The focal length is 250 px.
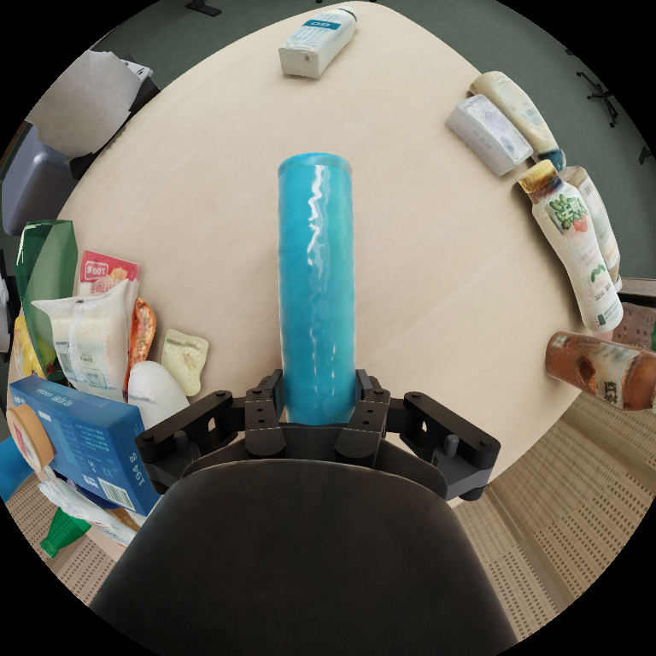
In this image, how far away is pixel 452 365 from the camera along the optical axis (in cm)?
23.0

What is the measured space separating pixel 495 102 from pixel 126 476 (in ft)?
1.67

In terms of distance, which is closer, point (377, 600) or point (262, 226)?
point (377, 600)

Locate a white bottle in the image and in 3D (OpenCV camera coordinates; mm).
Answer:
(585, 255), at (264, -74, 156)

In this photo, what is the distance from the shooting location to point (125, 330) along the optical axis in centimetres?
19.8

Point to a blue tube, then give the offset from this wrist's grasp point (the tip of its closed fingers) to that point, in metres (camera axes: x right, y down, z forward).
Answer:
[319, 258], offset (0.001, -0.073, -0.040)

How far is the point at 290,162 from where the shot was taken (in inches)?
4.63

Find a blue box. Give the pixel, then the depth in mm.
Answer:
(108, 453), 133 mm

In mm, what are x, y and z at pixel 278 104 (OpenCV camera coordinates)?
(-52, -231, 187)

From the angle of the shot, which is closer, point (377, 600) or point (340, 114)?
point (377, 600)

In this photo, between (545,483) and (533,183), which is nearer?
(533,183)

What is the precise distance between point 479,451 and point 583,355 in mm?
242

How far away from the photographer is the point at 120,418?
5.86 inches

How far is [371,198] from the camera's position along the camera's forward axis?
20.6cm

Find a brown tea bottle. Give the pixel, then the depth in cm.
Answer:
(571, 351), 18.7 cm

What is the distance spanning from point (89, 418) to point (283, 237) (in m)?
0.21

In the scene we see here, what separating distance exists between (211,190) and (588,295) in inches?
16.38

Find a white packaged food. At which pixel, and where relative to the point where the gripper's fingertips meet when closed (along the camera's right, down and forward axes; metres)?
(96, 352), offset (-0.222, -0.014, 0.012)

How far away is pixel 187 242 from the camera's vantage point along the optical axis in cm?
21.1

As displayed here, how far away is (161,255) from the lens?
8.37 inches

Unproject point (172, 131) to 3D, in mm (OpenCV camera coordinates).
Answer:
(-177, -224, 188)

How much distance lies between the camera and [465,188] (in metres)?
0.20
